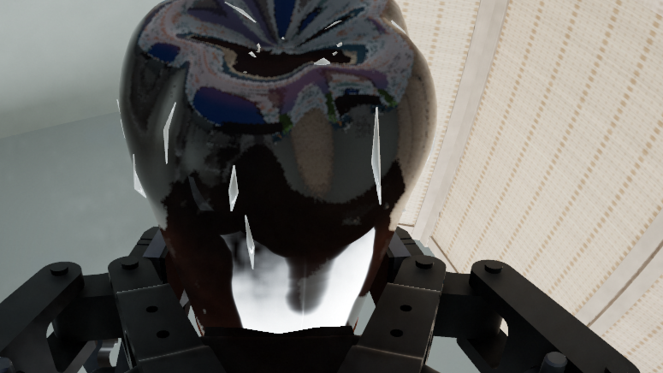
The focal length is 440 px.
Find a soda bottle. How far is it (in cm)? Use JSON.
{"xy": [256, 200], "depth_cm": 6.2}
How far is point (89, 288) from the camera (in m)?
0.102
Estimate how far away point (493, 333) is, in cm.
10.1
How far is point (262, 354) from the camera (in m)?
0.076
